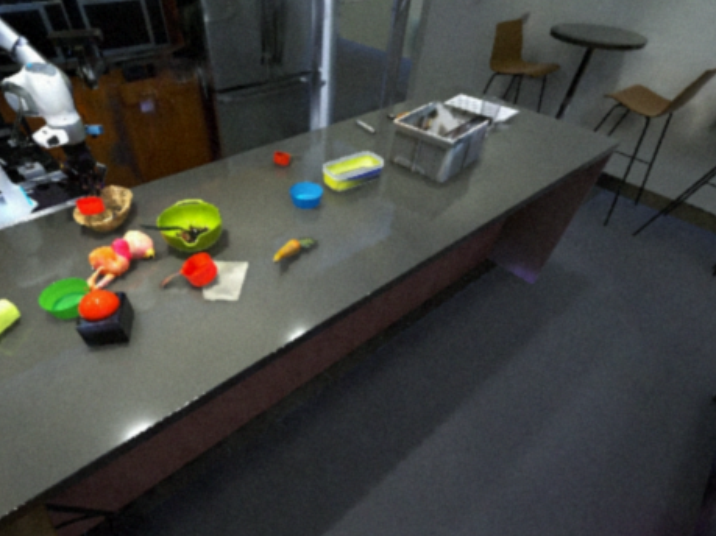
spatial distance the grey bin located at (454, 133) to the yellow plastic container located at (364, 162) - 0.36 meters
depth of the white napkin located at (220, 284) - 1.04 meters
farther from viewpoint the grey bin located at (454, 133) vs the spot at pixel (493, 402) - The spot at pixel (493, 402)
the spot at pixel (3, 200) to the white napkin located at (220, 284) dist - 0.88 meters
